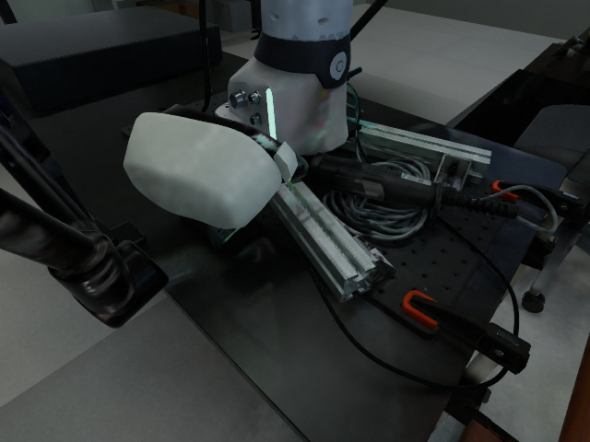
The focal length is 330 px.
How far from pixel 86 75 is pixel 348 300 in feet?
2.31

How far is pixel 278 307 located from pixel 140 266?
0.612 ft

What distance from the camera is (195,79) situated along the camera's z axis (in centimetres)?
82.1

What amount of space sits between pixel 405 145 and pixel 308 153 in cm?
16.1

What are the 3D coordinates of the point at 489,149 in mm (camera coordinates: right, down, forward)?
(352, -129, 590)

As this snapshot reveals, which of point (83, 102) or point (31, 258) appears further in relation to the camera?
point (83, 102)

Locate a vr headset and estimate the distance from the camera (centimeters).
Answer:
[190, 149], 28.7 centimeters

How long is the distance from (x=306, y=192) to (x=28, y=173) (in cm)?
26.9

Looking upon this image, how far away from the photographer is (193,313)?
13.32 inches

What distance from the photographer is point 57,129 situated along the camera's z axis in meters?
0.62

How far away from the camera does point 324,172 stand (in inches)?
16.84

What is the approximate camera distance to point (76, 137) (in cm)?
60.0

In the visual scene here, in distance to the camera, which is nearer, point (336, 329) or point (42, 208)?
point (42, 208)

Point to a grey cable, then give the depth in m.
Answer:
(356, 211), 0.407 m

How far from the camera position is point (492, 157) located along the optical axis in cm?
57.0

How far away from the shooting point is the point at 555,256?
114.4 cm

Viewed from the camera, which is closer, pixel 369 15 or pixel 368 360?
pixel 368 360

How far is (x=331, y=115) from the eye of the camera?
0.44m

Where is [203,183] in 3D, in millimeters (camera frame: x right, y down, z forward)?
(-78, -32, 277)
